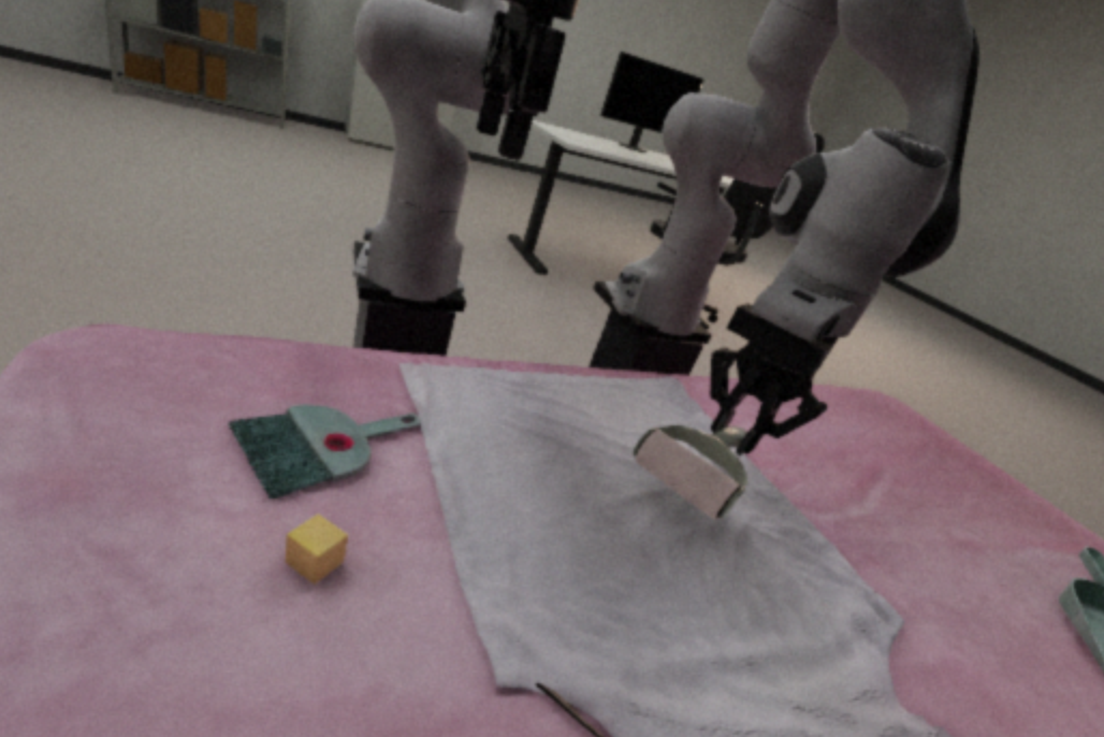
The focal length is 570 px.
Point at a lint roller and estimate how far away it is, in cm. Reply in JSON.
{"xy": [662, 465], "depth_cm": 58.8}
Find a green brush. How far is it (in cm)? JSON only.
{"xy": [299, 445], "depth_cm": 55.3}
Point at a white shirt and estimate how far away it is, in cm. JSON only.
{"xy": [643, 581], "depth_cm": 52.3}
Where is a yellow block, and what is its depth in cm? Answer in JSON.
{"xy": [312, 542], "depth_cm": 42.7}
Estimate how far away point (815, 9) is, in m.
0.77
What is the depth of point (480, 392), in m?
0.72
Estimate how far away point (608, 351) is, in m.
1.16
